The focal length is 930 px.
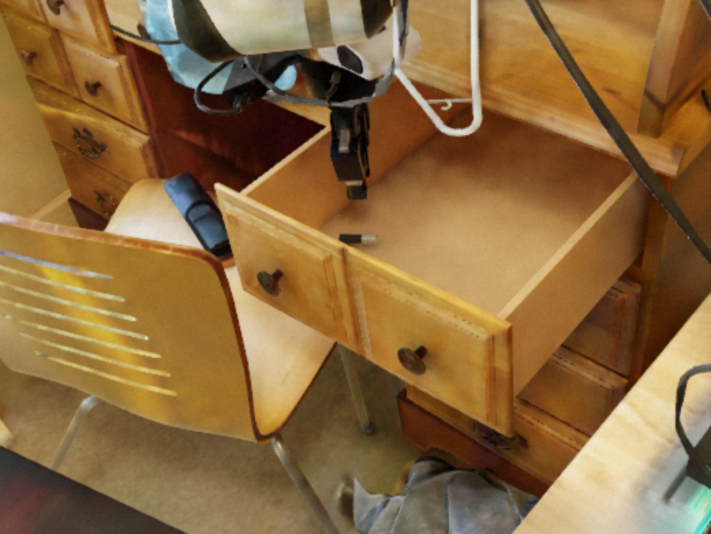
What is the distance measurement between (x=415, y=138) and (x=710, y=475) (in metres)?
0.688

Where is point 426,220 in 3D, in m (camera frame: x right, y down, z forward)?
(0.081, -0.053, 1.068)

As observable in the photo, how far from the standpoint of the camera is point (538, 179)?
3.596 ft

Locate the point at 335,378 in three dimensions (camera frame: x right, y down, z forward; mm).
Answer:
(-37, 205, 1718)

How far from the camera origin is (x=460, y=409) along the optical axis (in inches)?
34.85

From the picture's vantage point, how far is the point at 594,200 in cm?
105.7

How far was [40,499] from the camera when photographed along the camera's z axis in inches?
13.36

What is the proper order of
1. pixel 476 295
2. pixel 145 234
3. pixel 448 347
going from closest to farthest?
pixel 448 347 < pixel 476 295 < pixel 145 234

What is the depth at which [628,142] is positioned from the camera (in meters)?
0.345

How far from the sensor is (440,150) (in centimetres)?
116.0

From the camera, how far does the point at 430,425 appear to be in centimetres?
150.6

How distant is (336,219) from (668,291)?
1.264ft

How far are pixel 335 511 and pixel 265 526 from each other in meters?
0.114

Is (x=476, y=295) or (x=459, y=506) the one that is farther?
(x=459, y=506)

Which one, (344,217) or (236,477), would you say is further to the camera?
(236,477)

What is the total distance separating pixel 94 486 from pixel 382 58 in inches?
42.34

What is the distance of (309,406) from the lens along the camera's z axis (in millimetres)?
1679

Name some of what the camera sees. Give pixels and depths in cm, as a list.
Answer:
- wooden chair (105, 324): 93.3 cm
